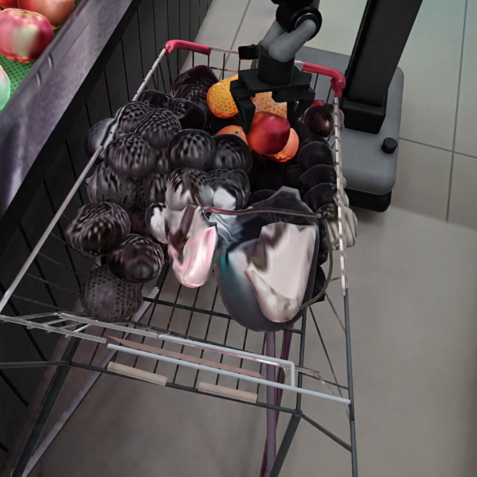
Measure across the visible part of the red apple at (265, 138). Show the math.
Actual size: about 7.3 cm
Edge pixels: (259, 153), (277, 114)
Apparent size = sqrt((277 - 259)^2 + (153 - 114)^2) = 43 px
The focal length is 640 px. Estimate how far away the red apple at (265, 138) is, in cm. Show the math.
Depth = focal length * actual size / apparent size = 640 * 7.3 / 43 = 108.7 cm
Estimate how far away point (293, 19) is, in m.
0.940
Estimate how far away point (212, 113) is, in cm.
130.2
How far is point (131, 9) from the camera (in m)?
1.171
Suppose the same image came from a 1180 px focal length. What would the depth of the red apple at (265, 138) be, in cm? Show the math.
Depth = focal length * actual size / apparent size = 1180 * 7.3 / 43 = 200.3 cm
